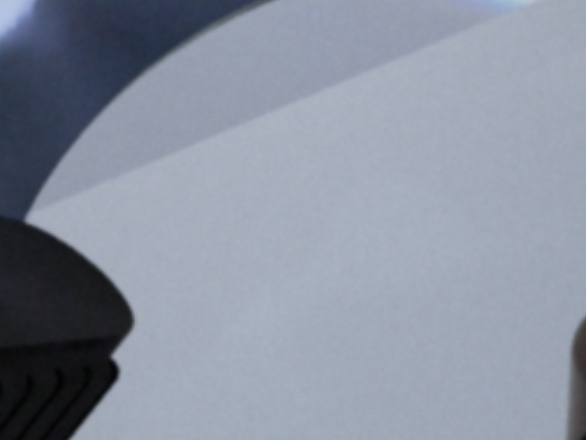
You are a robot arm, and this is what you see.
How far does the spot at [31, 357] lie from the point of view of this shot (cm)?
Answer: Around 9.8 cm
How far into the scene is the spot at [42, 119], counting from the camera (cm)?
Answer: Around 11.5 cm
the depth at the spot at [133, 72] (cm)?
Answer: Around 11.1 cm
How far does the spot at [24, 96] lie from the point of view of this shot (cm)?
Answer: Around 11.5 cm
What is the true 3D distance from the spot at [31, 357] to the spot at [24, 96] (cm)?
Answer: Around 2.5 cm
